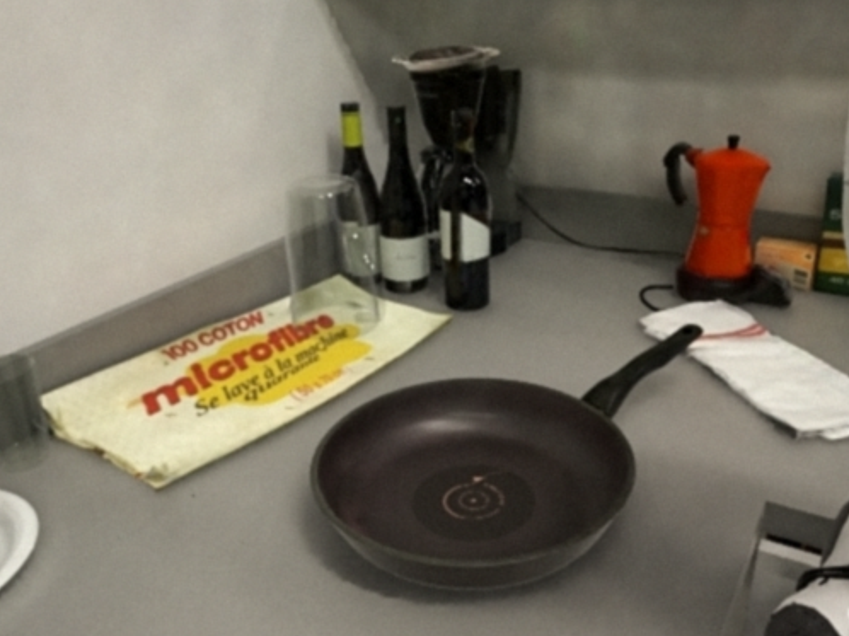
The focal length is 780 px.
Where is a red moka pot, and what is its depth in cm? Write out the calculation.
Pixel: (721, 176)
Endpoints: (714, 150), (731, 277)
Span in the image = sqrt((731 - 714)^2 + (277 - 150)^2) = 128 px
Actual span ≈ 19.2 cm
Distance from the camera = focal length * actual span / span in the image = 780 * 19.2 / 128 = 117.0 cm
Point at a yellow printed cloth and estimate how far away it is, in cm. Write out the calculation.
Pixel: (249, 384)
Endpoints: (85, 449), (420, 309)
Span in the image = sqrt((420 - 85)^2 + (449 - 309)^2) = 363 px
Actual span ≈ 51.2 cm
Distance from the camera = focal length * actual span / span in the image = 780 * 51.2 / 363 = 110.0 cm
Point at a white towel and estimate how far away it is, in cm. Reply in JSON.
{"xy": [779, 386], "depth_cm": 97.1}
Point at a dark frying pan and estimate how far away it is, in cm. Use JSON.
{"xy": [514, 479], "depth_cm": 81.9}
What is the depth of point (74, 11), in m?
0.892
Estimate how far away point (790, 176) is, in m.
1.271
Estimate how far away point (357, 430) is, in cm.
84.4
